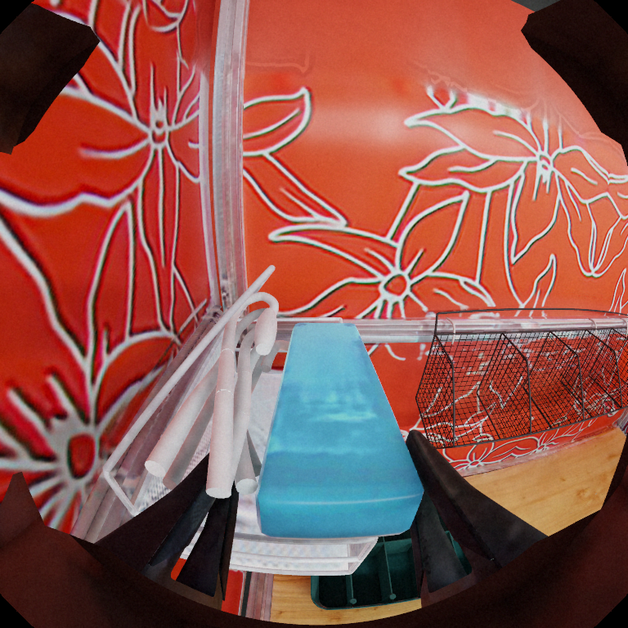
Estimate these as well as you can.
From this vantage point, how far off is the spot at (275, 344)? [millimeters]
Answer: around 214 millimetres
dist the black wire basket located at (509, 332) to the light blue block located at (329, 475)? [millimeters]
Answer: around 403 millimetres
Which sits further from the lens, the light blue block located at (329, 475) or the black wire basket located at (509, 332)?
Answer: the black wire basket
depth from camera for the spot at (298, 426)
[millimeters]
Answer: around 102 millimetres
